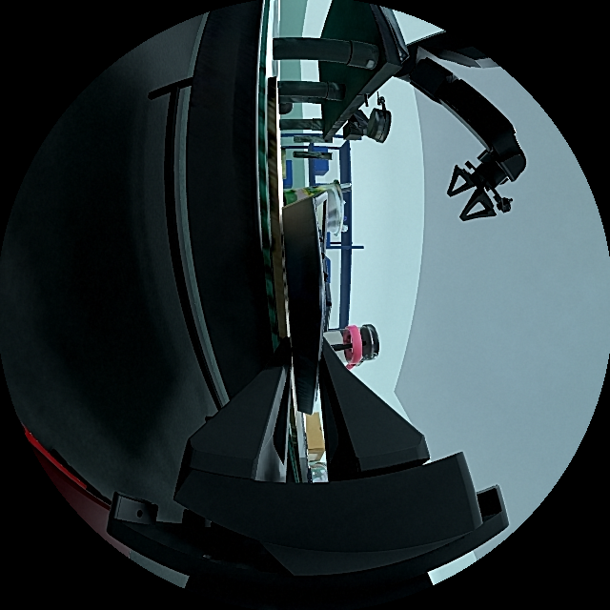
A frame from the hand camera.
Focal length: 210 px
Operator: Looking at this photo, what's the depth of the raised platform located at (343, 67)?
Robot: 7.1 inches
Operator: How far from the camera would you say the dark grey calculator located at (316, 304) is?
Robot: 2.6 inches
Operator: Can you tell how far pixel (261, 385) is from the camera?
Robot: 2.6 inches
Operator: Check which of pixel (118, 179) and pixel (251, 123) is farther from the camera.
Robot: Pixel (118, 179)
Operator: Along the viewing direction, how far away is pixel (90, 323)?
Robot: 19.8 inches
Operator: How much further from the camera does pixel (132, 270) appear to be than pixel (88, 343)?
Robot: 11.9 inches
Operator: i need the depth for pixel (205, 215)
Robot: 3.9 inches
